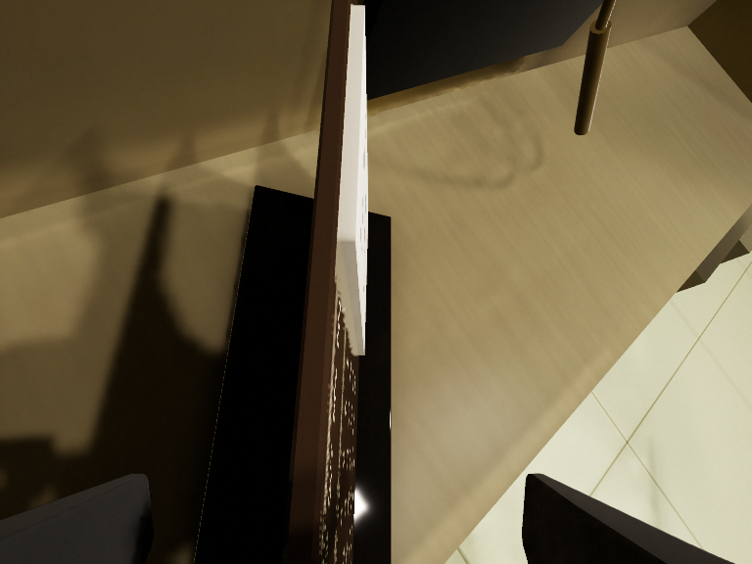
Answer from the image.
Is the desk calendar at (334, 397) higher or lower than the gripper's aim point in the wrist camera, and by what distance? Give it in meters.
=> Move 0.019 m up.
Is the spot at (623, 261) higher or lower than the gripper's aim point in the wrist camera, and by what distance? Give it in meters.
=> Move 0.011 m up.
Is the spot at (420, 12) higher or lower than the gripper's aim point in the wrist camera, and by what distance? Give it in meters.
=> Move 0.140 m up.
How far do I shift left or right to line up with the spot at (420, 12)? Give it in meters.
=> Estimate: 0.027 m right.
